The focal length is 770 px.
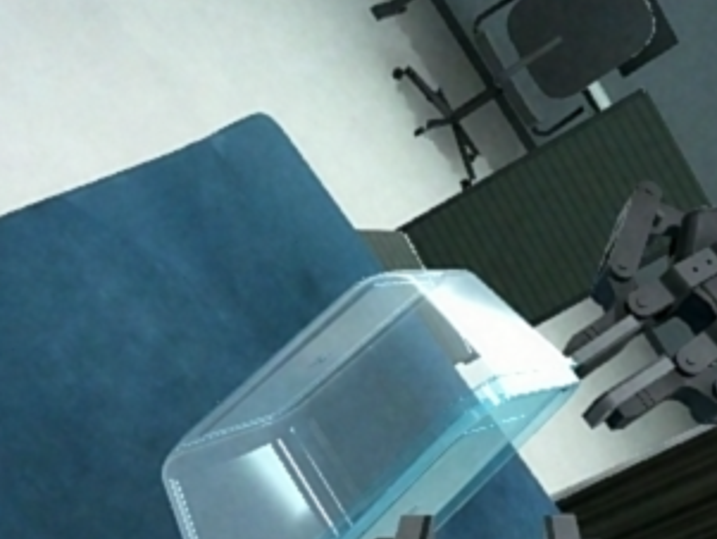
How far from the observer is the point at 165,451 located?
0.958 feet

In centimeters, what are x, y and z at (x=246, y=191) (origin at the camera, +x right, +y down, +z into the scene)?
(-5.7, -4.1, 44.1)

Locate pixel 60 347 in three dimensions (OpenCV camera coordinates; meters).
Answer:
(-0.098, 0.028, 0.283)

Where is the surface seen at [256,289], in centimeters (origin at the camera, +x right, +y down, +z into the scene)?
(-4.8, 1.1, 39.6)

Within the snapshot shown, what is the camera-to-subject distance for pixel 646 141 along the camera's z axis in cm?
128.4

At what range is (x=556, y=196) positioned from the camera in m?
1.323

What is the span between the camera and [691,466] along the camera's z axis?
42.28 inches

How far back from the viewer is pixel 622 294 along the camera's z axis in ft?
1.007

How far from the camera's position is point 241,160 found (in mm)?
456

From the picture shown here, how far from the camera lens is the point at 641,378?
0.281 meters

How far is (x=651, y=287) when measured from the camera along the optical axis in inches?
11.98

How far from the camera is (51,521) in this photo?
243mm
